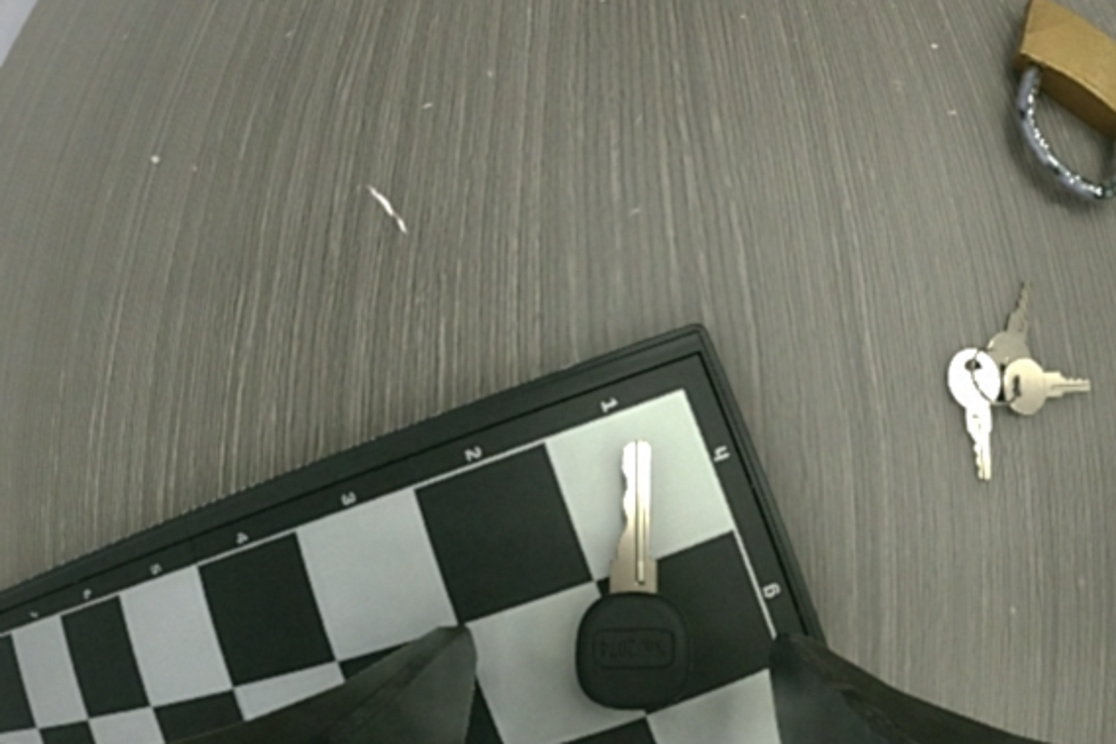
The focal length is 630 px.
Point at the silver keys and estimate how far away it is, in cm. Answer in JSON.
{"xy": [981, 383], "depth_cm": 17.3}
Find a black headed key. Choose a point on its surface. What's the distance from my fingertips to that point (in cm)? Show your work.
Where the fingertips would meet: at (622, 629), depth ≈ 11.3 cm
Black headed key: at (626, 627), depth ≈ 13.7 cm
Forward = object depth - fingertip depth = 13.7 - 11.3 = 2.4 cm
Right of the fingertips ≈ 0.1 cm
Down from the fingertips ≈ 0.9 cm
Straight-line distance = √(forward² + right² + down²) = √(2.4² + 0.1² + 0.9²) = 2.6 cm
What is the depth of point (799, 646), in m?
0.105
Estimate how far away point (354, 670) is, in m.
0.140
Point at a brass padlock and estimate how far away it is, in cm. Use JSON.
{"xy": [1067, 61], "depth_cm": 18.4}
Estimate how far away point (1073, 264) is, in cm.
18.5
